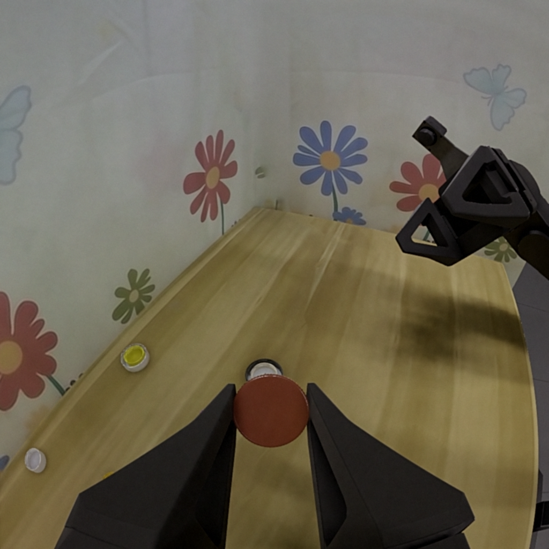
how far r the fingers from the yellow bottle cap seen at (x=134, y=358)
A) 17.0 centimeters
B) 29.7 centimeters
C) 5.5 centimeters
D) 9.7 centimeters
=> B
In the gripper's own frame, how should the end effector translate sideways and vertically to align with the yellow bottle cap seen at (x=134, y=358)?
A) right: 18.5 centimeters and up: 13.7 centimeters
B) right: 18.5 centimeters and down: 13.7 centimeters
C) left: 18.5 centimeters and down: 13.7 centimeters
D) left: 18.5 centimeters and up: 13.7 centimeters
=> C
